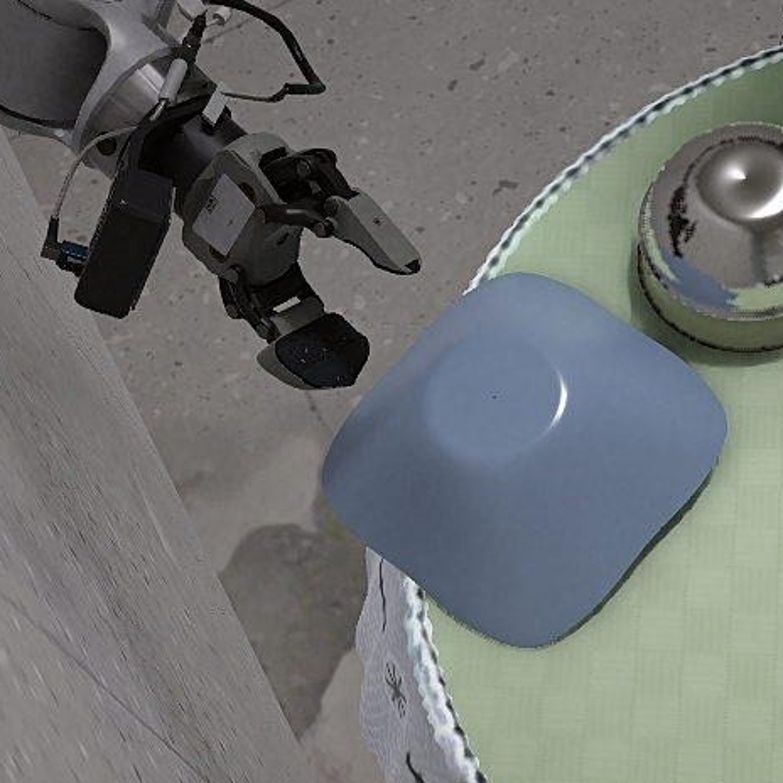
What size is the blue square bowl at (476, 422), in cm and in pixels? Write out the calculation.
True size ~ 18.3 cm
Opposite edges: (412, 580), (631, 325)
Size in the image = sqrt((631 - 412)**2 + (580 - 325)**2) = 336 px
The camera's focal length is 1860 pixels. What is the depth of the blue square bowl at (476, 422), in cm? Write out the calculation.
Depth = focal length * true size / size in the image = 1860 * 18.3 / 336 = 101.3 cm
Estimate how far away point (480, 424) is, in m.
0.95
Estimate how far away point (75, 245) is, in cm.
89.5
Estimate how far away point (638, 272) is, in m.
1.06
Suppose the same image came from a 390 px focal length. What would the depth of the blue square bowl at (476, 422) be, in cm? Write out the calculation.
Depth = focal length * true size / size in the image = 390 * 18.3 / 336 = 21.2 cm
